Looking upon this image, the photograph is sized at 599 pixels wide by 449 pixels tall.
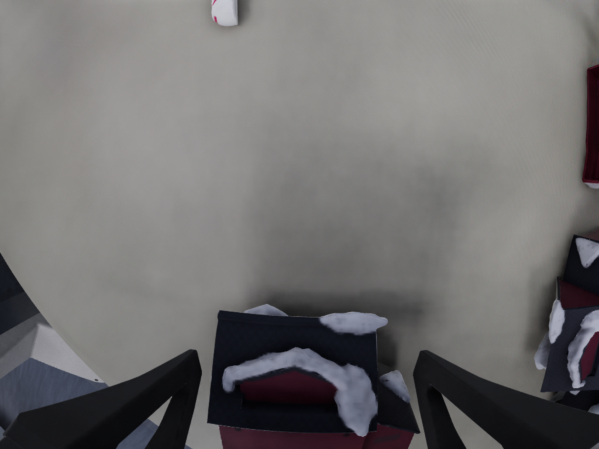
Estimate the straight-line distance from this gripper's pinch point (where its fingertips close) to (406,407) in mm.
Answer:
51

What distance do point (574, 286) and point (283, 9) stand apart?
225mm

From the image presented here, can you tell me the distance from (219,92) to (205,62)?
0.060 feet

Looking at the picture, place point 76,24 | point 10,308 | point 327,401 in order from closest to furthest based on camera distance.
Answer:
point 327,401, point 76,24, point 10,308

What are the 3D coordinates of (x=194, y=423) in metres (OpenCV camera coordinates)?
(-0.070, 0.132, 0.147)

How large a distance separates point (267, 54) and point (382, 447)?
0.18 metres

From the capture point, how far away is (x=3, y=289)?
0.835 ft

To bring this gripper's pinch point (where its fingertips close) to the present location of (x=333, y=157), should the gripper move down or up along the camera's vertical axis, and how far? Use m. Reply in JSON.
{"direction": "up", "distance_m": 0.086}

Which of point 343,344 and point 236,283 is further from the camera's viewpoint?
point 236,283

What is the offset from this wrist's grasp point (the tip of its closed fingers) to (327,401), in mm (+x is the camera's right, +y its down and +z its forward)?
(7, 7, -13)

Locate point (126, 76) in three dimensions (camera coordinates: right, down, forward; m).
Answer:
(-0.092, -0.078, 0.117)

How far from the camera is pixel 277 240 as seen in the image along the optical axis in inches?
5.03

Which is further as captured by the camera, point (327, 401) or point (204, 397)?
point (204, 397)

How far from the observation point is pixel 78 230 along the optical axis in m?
0.13

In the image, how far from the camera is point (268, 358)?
92 mm

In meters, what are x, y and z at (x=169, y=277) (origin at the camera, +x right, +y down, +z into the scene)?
(-0.066, 0.027, 0.132)

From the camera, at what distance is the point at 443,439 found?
0.07 metres

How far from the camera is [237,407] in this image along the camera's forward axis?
83 mm

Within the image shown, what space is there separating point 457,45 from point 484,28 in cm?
2.7

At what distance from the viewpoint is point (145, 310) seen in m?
0.14

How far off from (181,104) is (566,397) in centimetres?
32.3

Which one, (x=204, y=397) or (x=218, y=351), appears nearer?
(x=218, y=351)

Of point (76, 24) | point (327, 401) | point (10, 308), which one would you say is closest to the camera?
point (327, 401)

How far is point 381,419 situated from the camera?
8.9 centimetres

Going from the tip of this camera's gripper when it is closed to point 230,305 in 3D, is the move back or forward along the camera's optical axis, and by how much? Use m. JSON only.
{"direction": "forward", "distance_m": 0.031}

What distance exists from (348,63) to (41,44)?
8.42 inches

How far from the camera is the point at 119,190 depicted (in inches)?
4.96
